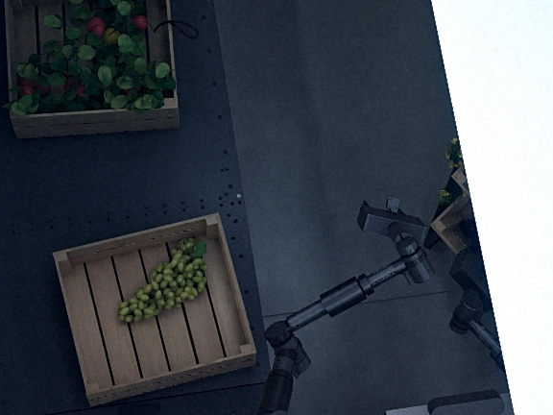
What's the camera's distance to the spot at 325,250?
Its depth is about 5.05 meters.
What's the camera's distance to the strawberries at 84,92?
Its depth is about 4.47 meters.
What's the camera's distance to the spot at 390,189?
Its depth is about 5.12 meters.
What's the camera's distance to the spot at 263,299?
Its depth is about 5.00 meters.
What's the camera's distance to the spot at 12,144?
Its depth is about 4.61 meters.
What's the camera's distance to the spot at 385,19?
Its depth is about 5.29 meters.
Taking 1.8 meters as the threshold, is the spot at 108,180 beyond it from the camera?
yes
